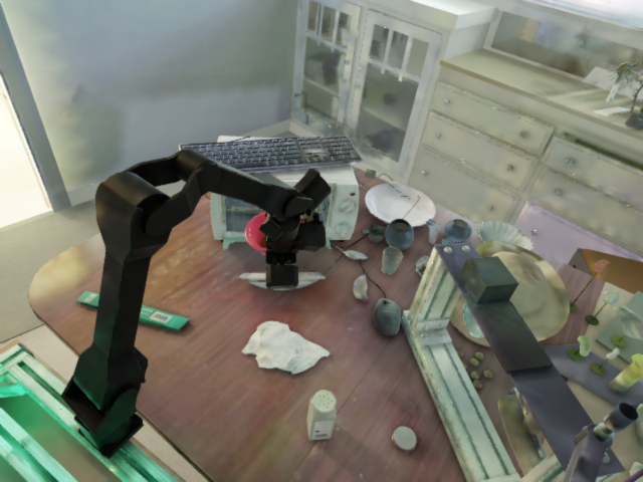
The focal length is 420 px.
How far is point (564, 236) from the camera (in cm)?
214.1
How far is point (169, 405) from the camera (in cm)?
78.6
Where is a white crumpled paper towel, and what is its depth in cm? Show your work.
Position in the image: (273, 334)
Edge pixels: (254, 333), (308, 368)
Span in the image = sqrt((308 - 254)**2 + (368 - 333)**2) = 64 px
Real span ~ 14.2 cm
Distance from the camera = focal length * real span / span in the image = 420 * 14.2 / 64 = 93.2 cm
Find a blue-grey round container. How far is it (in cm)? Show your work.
Position in the image: (395, 237)
Edge pixels: (386, 227), (412, 240)
Span in the image = sqrt((412 - 386)**2 + (240 - 227)**2) = 29 px
Real span ~ 7.8 cm
Distance from the camera = focal length * real span / span in the image = 420 * 7.8 / 29 = 113.0 cm
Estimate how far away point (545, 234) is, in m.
2.206
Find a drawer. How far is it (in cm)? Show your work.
Position in the image: (491, 158)
Edge pixels: (427, 124), (531, 175)
Span in the image = sqrt((531 - 427)**2 + (175 - 124)**2) = 116 px
Real span ~ 63.1 cm
Distance from the camera = focal length * real span / span in the image = 420 * 63.1 / 116 = 228.5 cm
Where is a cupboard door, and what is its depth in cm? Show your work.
Position in the image: (392, 133)
Edge pixels: (367, 158), (405, 21)
Span in the image = sqrt((405 - 367)**2 + (158 - 21)**2) = 142 px
Real span ~ 85.5 cm
Distance from the camera = focal length * real span / span in the image = 420 * 85.5 / 142 = 252.9 cm
